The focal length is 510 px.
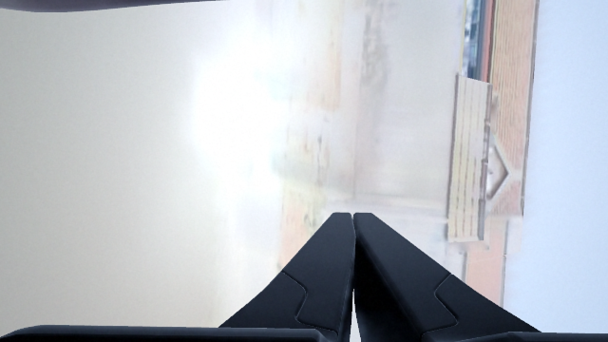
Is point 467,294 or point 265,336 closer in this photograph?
point 265,336

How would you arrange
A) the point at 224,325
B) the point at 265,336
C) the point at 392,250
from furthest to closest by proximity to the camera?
the point at 392,250 → the point at 224,325 → the point at 265,336

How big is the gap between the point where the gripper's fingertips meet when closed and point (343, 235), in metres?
0.019

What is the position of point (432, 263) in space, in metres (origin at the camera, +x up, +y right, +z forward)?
(-0.015, 0.021, 0.083)

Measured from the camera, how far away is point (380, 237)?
0.096 metres

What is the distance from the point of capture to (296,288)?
0.074 meters

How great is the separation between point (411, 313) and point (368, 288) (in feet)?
0.079

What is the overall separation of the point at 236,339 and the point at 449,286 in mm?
45

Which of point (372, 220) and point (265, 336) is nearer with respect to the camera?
point (265, 336)

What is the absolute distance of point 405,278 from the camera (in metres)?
0.078

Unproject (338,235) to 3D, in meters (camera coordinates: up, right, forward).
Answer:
(-0.012, 0.007, 0.096)

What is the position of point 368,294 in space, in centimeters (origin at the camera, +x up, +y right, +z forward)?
(-2.2, 1.1, 9.1)

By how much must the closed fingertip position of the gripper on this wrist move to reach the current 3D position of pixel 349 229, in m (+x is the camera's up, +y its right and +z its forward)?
(0.003, -0.002, -0.015)

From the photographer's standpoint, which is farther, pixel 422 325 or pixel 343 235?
pixel 343 235

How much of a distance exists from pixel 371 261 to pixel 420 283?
0.042ft

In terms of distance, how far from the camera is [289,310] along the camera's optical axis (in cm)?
6.8

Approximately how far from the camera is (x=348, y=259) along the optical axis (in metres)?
0.085

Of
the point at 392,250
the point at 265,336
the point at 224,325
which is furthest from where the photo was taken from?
the point at 392,250

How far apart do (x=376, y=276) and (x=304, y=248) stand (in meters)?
0.014

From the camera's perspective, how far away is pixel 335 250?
0.089m

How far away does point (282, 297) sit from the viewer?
0.071 metres

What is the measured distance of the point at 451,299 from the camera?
0.071 metres

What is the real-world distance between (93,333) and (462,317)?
0.149 feet

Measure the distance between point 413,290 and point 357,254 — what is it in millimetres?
26

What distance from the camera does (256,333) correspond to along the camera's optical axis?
0.040 meters
